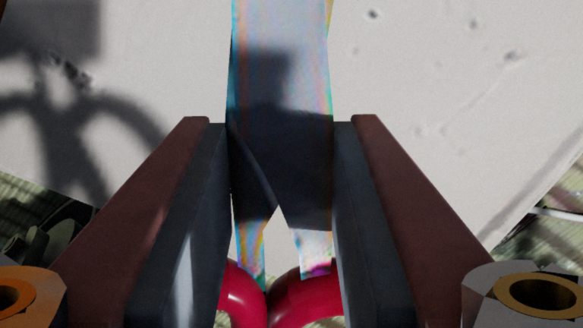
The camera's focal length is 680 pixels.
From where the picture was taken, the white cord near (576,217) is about 24.1 in away.
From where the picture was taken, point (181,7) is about 8.4 in away.
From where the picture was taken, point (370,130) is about 3.9 in away.
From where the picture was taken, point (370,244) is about 2.5 in away.
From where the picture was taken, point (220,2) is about 8.4 in away.
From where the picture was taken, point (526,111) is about 9.3 in away.
